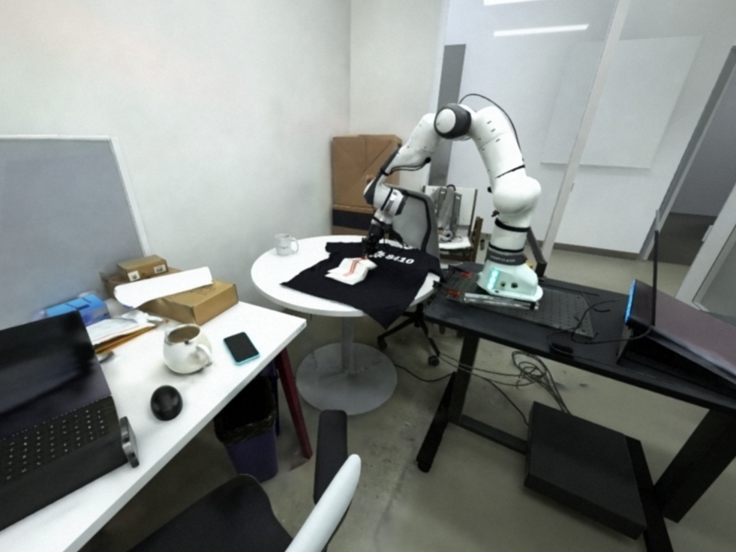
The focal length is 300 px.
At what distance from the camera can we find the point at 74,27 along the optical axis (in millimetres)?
935

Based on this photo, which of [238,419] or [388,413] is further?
[388,413]

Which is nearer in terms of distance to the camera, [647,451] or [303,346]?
[647,451]

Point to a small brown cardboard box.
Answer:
(144, 269)

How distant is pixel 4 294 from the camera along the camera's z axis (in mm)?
864

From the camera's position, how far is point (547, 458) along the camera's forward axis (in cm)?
121.2

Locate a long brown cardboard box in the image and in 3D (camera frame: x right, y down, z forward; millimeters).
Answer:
(178,304), at (-609, 90, 959)

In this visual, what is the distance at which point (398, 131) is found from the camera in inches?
102.24

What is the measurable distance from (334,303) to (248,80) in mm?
1319

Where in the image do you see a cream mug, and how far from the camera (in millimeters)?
(186, 358), 753 millimeters

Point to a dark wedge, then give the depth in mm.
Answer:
[659,312], 876 mm

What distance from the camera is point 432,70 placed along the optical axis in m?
2.336

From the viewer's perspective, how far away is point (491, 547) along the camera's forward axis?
1.077 m

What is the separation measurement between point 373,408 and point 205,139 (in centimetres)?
157.4

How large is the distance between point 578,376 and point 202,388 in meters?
2.107

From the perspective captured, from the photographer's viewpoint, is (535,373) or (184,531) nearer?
(184,531)

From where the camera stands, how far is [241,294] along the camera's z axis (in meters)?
1.833

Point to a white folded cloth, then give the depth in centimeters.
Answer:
(358,273), 132.0 centimeters

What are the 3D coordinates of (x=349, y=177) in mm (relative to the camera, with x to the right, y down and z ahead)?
(-161, -823, 2514)

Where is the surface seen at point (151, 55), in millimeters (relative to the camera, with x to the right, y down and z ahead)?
(-826, -843, 1148)

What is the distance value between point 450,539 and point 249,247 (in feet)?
5.568

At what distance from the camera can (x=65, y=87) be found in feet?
3.084
